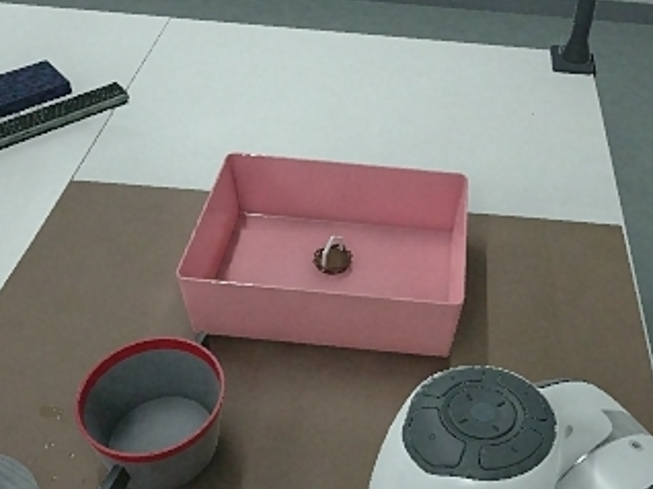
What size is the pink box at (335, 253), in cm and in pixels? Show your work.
Physical size ≈ 33.1 cm
Edges: (191, 240), (466, 266)
Size in pixels = sqrt((466 - 191)^2 + (266 - 240)^2) = 276 px
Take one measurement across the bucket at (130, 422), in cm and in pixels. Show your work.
Physical size ≈ 12.4 cm
Edges: (84, 437), (221, 409)
Size in pixels = sqrt((221 - 84)^2 + (437 - 409)^2) = 140 px
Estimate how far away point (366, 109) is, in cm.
135.2
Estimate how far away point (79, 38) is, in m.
1.481
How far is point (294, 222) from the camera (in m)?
1.115
